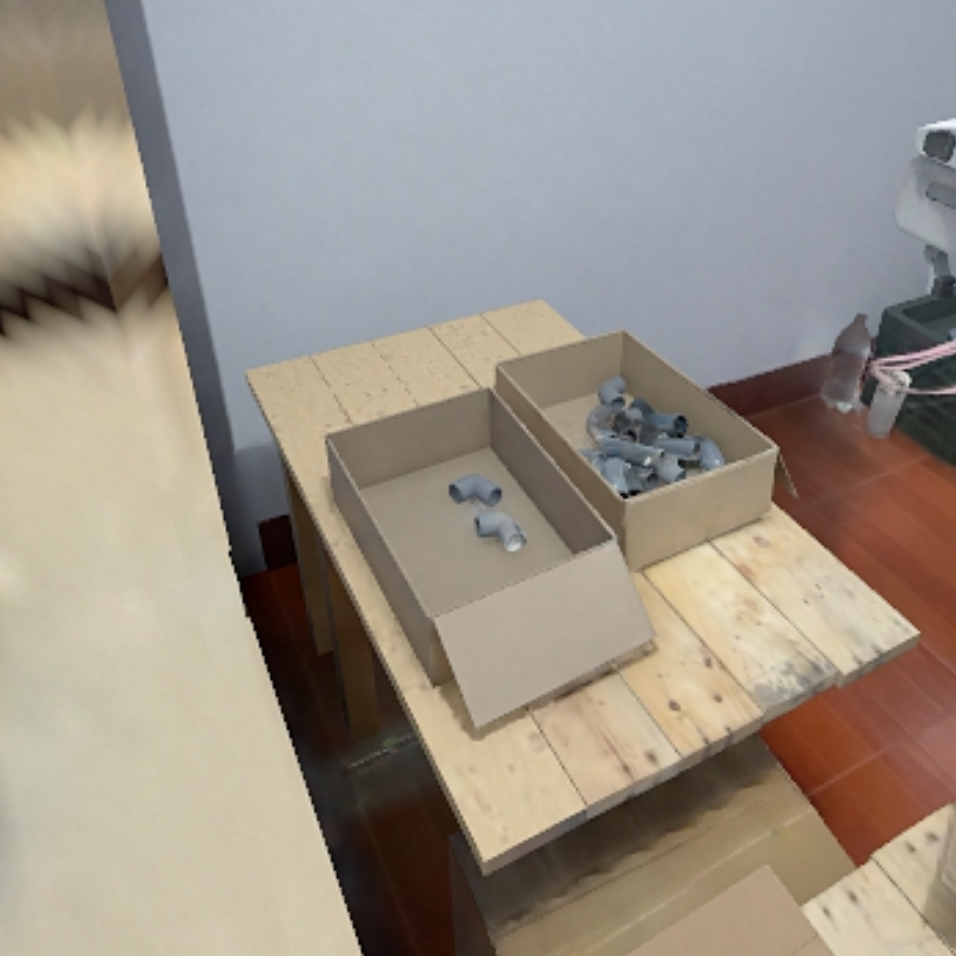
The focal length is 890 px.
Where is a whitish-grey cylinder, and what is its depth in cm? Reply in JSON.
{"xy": [891, 392], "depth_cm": 205.0}
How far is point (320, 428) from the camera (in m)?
1.15
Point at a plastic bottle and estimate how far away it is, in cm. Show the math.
Position in the image: (849, 356)
Endpoints: (832, 404), (864, 314)
Apparent size = √((864 - 832)² + (404 - 314)²) = 96 px
Actual size ≈ 24.5 cm
Distance from the camera = focal length × actual size / apparent size = 890 × 24.5 / 96 = 227.1 cm
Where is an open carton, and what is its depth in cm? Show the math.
Position in the image: (406, 535)
Endpoints: (382, 592), (578, 491)
Apparent size = √((578 - 382)² + (592 - 491)²) = 220 px
Actual size ≈ 22.3 cm
Distance from the camera = focal length × actual size / apparent size = 890 × 22.3 / 220 = 90.2 cm
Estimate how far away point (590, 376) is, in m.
1.20
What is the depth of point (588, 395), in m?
1.22
